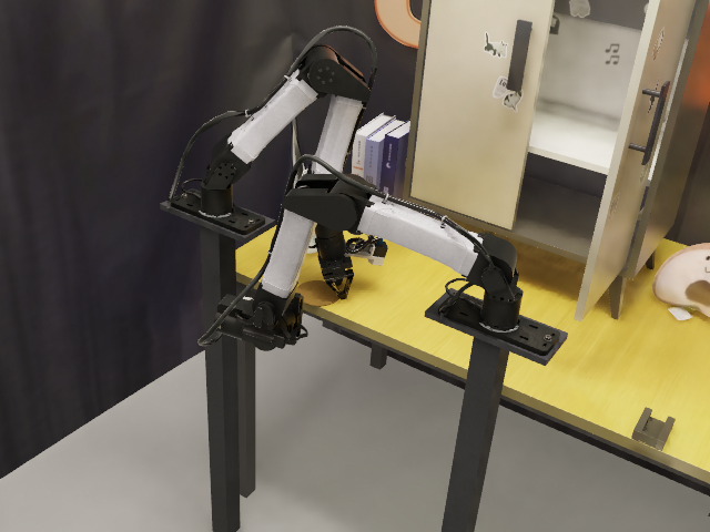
i need the depth for the spot at column 322, row 255
In metres, please. Answer: 1.75 meters
Determine whether the spot at column 496, row 65 is positioned farther from the camera than the white book at column 355, row 170. Answer: no
Camera distance of the spot at column 571, row 216 (metres)? Answer: 1.92 meters
Which is nearer to us in this shot, the spot at column 521, row 142 or the spot at column 345, row 213? Answer: the spot at column 345, row 213
